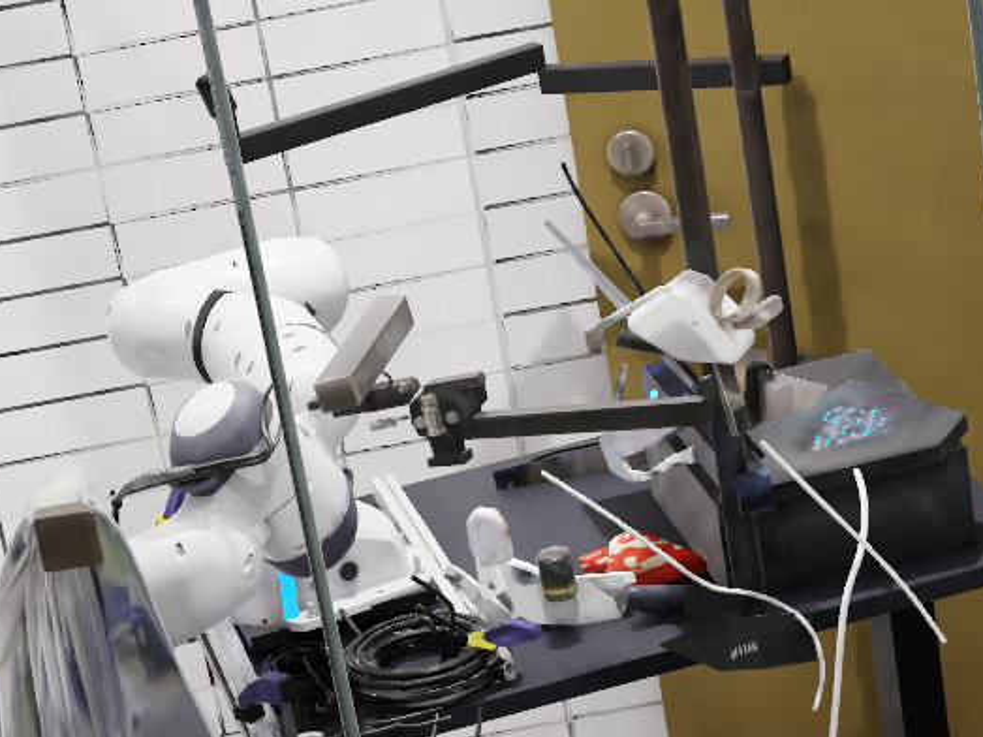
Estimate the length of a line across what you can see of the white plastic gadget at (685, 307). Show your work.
Physical size: about 8.3 cm
Endpoints: (672, 356), (696, 272)
Apparent size = sqrt((696 - 672)^2 + (356 - 272)^2) = 87 px
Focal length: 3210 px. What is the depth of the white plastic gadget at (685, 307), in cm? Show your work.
Depth = focal length * physical size / apparent size = 3210 * 8.3 / 87 = 306.2 cm
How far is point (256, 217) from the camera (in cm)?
410.7
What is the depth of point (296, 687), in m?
3.233
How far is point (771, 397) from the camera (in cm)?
314.5
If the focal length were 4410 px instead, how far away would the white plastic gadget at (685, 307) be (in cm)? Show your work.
Depth = focal length * physical size / apparent size = 4410 * 8.3 / 87 = 420.7 cm
